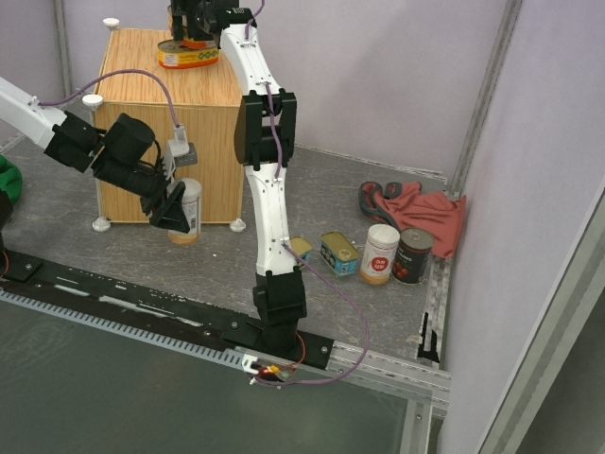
Depth reading at the black canned food at pixel (402, 269)? [meters] Answer in JSON.
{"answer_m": 1.35}
Give the depth of the round canned food at pixel (192, 219) relative to the camera. [meters] Answer in JSON.
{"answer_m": 1.22}
Camera distance of the rectangular canned food at pixel (336, 259)? [meters] Answer in JSON.
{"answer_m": 1.34}
Depth estimate for point (581, 281), please. [meters] Answer in JSON.
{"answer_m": 0.64}
How far from the rectangular canned food at pixel (336, 259) is the black canned food at pixel (402, 269)? [meters] Answer in JSON.
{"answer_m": 0.14}
For this image, determine the depth of point (163, 234). [meters] Answer in JSON.
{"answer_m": 1.41}
Compute the depth of point (471, 116) in camera coordinates. [meters] Answer in JSON.
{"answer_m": 1.67}
